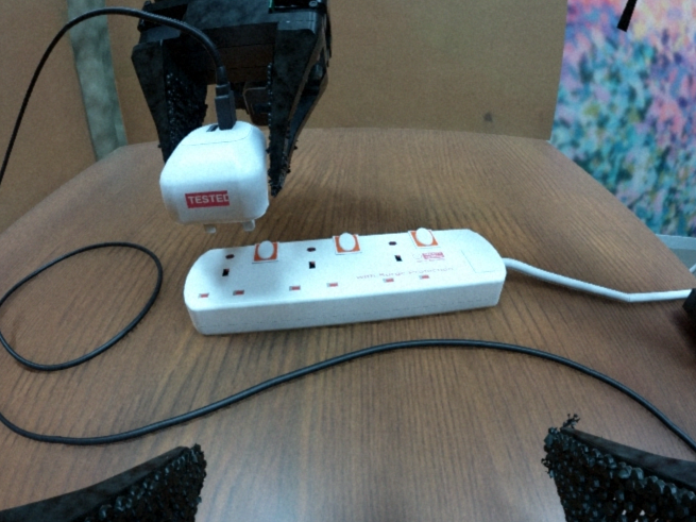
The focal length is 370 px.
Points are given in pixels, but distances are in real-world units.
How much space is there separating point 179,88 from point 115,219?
0.251 metres

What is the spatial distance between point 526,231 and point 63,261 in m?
0.437

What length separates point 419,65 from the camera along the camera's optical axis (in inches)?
20.67

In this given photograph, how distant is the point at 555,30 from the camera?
462mm

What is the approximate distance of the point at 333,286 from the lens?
8.27 inches

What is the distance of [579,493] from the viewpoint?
0.066m

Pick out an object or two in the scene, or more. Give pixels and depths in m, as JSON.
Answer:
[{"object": "black usb charging cable", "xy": [72, 364], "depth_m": 0.183}, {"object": "white power strip", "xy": [412, 258], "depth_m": 0.231}, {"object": "white charger plug", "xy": [213, 186], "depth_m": 0.150}]

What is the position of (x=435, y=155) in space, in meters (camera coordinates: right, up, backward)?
(0.115, 0.140, -0.472)

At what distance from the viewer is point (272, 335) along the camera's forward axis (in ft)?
0.696

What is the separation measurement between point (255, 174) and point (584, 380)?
0.203m

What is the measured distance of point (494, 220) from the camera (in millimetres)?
323

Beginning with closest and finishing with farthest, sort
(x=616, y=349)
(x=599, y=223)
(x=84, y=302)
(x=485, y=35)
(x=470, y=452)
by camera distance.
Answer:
(x=470, y=452) → (x=616, y=349) → (x=84, y=302) → (x=599, y=223) → (x=485, y=35)

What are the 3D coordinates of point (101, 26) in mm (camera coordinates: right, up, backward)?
(-447, 427, -474)

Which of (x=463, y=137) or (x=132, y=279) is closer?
(x=132, y=279)

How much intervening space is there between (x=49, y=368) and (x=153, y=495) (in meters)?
0.191

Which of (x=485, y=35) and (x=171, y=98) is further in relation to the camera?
(x=485, y=35)

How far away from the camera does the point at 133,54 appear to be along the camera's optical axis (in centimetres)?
14.5

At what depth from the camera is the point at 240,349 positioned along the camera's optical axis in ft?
0.666
